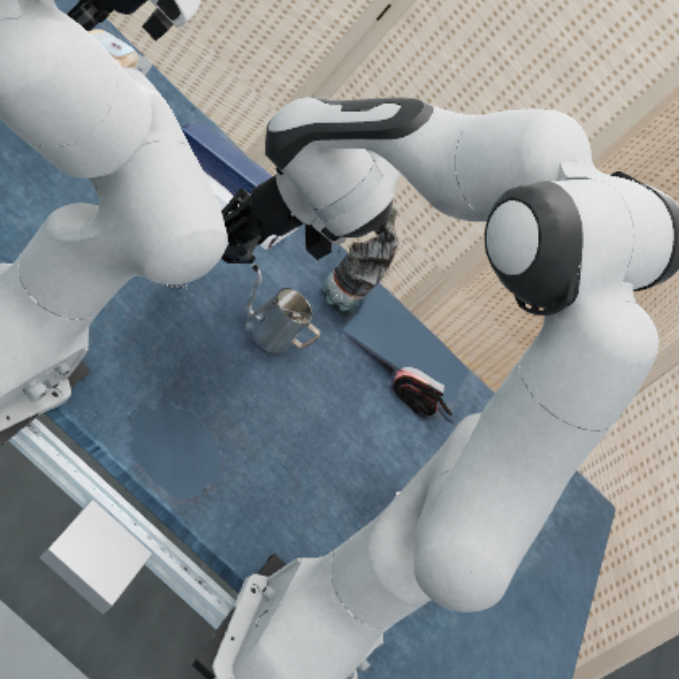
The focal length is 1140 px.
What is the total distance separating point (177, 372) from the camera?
1.562m

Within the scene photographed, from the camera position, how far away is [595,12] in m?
2.105

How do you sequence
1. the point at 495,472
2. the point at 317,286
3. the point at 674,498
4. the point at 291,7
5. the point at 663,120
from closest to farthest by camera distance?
1. the point at 495,472
2. the point at 317,286
3. the point at 674,498
4. the point at 663,120
5. the point at 291,7

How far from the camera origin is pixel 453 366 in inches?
78.23

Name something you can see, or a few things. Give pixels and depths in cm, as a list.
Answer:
- metal gooseneck pitcher (280,320): 166.4 cm

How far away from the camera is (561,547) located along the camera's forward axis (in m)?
1.877

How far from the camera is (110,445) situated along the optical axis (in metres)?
1.419

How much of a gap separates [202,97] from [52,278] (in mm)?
1331

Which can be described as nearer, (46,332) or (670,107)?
(46,332)

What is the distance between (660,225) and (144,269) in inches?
19.91

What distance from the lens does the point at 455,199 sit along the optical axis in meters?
1.170

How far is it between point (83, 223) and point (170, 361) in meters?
0.378

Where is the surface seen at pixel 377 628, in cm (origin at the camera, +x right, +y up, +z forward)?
(4.4, -33.1, 131.3)

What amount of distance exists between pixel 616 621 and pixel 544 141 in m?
1.212

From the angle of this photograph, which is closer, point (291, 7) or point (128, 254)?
point (128, 254)

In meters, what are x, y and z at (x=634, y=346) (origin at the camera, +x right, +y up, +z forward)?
(0.267, -0.007, 1.028)

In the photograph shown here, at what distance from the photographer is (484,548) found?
1.120m

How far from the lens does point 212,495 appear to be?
4.838 ft
